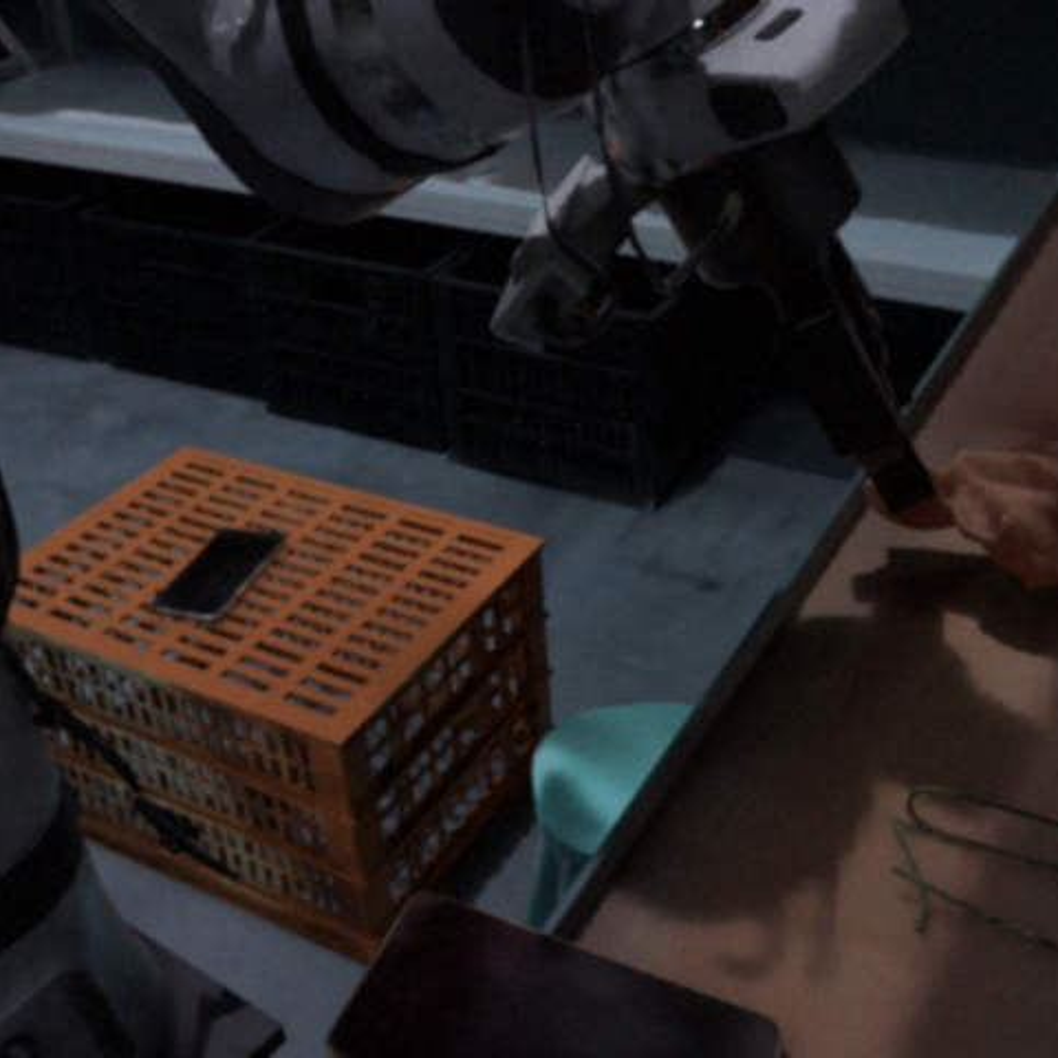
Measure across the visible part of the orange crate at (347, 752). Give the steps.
True size ~ 43.5 cm
Opposite edges: (220, 901), (330, 483)
Size in pixels = sqrt((330 - 220)**2 + (901 - 483)**2) = 432 px
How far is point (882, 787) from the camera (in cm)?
62.2
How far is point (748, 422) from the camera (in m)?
2.197
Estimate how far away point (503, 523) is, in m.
1.980
